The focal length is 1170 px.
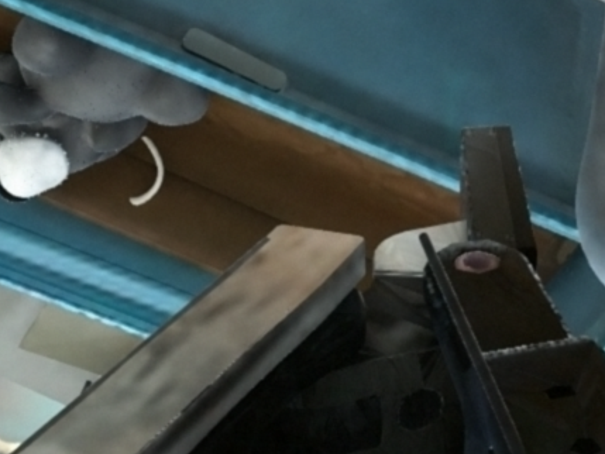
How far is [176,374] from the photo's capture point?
10.1 cm

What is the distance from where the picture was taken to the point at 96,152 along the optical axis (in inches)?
12.67

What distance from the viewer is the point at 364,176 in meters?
0.33

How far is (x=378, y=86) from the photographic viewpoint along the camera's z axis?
0.946 feet

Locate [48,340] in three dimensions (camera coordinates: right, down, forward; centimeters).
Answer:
(-36.7, 16.6, 174.6)

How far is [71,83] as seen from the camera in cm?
29.5

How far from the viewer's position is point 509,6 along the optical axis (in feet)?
1.10

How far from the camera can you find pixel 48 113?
0.989 feet

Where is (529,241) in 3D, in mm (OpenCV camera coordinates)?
(26, 2, 131)

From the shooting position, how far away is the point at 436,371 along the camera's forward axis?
0.12m

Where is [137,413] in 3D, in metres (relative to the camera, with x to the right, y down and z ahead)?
(-0.013, 0.015, 0.097)

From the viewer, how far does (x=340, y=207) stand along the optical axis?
0.34m
